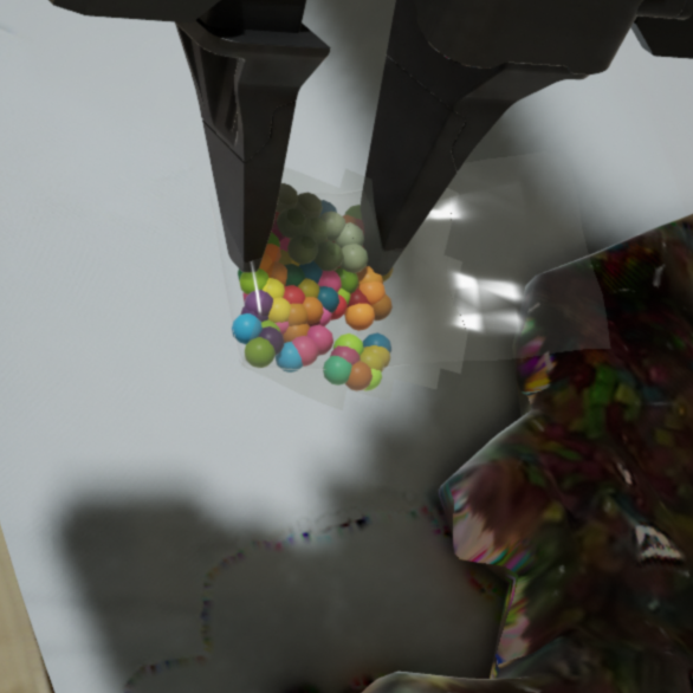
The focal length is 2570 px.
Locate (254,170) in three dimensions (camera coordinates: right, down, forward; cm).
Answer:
(-2.2, -4.2, 62.0)

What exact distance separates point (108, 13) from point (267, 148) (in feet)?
0.228

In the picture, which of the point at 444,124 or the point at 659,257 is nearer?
the point at 444,124

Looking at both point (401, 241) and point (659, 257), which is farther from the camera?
point (659, 257)

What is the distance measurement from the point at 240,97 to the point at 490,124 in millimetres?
70

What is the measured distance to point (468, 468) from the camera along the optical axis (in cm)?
84.8

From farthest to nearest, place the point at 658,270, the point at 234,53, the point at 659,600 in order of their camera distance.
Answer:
1. the point at 658,270
2. the point at 659,600
3. the point at 234,53

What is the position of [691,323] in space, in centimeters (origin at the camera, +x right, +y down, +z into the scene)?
(12.3, -0.8, 91.8)

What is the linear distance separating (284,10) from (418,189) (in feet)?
0.238

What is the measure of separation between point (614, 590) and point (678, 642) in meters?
0.027

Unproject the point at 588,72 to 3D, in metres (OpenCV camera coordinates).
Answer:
(0.054, -0.061, 0.569)

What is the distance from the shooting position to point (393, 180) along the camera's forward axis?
0.651 metres

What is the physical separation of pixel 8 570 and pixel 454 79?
0.161 meters

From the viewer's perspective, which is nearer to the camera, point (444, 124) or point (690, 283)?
point (444, 124)

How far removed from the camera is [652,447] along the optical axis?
87.1 centimetres

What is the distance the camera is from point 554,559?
2.739 feet

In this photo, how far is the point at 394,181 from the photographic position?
65.0 centimetres

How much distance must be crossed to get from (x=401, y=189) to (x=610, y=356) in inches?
9.97

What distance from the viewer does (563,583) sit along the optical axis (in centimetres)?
83.0

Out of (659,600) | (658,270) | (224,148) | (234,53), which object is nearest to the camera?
(234,53)

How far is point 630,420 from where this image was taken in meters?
0.875

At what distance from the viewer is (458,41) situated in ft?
1.808

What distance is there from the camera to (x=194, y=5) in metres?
0.570
